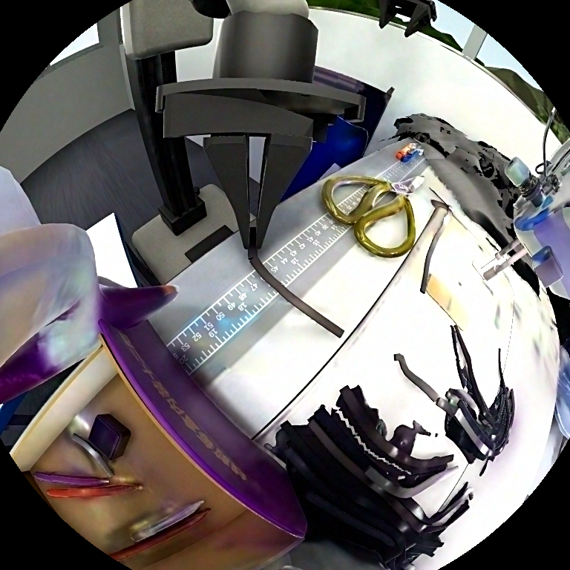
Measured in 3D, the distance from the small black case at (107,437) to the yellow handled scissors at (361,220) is 0.242 metres.
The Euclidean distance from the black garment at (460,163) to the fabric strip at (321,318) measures 0.443 metres.
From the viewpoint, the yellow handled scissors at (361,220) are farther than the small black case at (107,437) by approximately 0.100 metres.
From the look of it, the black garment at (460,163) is 0.296 metres from the camera.
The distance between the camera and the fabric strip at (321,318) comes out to 0.143 metres.
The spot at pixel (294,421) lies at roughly 0.115 metres from the camera.
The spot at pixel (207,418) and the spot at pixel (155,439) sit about 0.051 metres from each other.
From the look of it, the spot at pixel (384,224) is 0.196 metres from the camera.
